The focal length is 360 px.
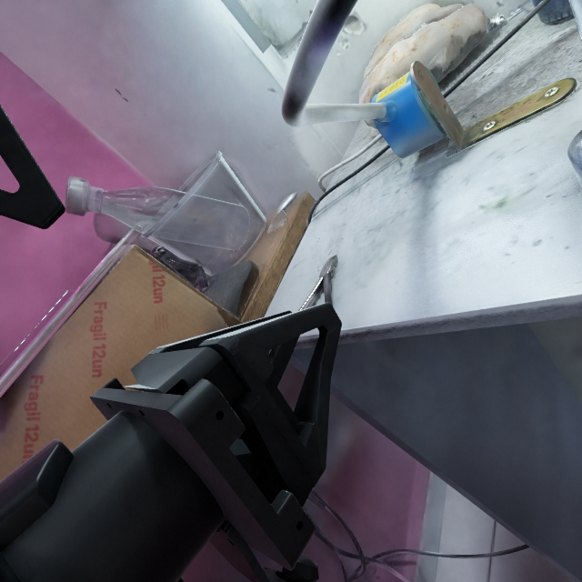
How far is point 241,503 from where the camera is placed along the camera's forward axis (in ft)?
0.334

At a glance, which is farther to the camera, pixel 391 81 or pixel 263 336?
pixel 391 81

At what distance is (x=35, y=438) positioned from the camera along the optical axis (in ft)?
0.811

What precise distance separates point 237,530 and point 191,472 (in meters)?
0.030

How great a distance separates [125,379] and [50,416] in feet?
0.180

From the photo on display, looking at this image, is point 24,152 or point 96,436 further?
point 24,152

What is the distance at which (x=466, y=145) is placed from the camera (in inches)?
9.24

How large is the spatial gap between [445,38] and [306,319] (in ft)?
0.944

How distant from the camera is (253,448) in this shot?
13.9 centimetres

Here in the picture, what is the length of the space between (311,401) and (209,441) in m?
0.066

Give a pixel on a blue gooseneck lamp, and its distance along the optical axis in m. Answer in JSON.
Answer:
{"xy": [414, 117], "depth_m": 0.230}

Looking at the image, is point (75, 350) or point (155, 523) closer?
point (155, 523)

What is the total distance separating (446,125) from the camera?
9.08 inches

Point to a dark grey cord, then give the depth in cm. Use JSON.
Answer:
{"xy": [492, 53], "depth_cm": 24.4}

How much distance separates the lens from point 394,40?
13.38 inches

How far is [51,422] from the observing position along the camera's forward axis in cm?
25.0

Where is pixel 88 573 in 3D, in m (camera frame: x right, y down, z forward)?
(-0.053, 0.074, 0.095)

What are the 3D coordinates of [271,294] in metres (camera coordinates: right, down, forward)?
(-0.023, 0.004, 0.426)

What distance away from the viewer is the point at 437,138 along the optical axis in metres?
0.238
